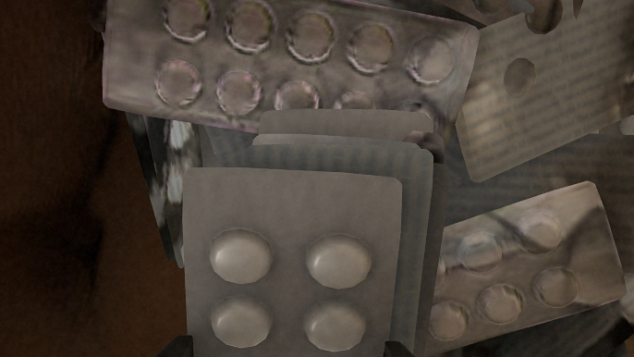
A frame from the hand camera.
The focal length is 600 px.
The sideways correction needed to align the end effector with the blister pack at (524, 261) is 6 centimetres right.
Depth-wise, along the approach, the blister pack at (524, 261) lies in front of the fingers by 3 centimetres.
